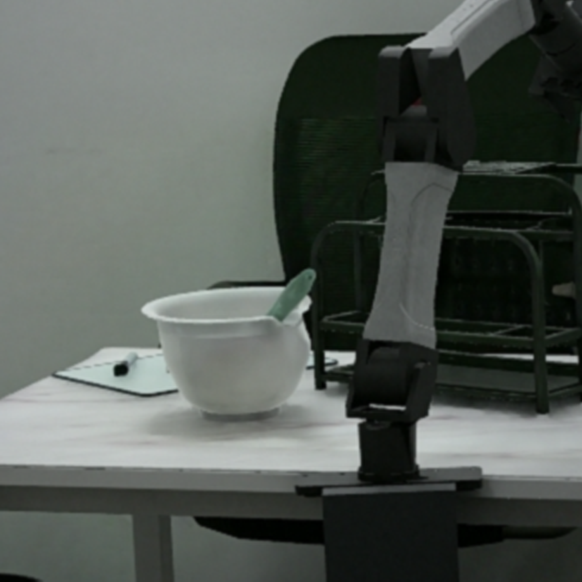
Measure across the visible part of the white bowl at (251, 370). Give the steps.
Real size ≈ 17.1 cm
Edges: (164, 359), (310, 350)
Size in pixels = √((310 − 164)² + (359 − 350)²) = 146 px
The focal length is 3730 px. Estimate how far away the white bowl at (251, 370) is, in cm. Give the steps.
Distance = focal length × real size / size in pixels = 3730 × 17.1 / 146 = 436.9 cm
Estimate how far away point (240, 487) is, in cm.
406.9
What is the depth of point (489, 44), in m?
4.075
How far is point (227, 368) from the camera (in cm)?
428.6
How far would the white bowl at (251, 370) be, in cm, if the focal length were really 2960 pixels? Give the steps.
Distance = focal length × real size / size in pixels = 2960 × 17.1 / 146 = 346.7 cm
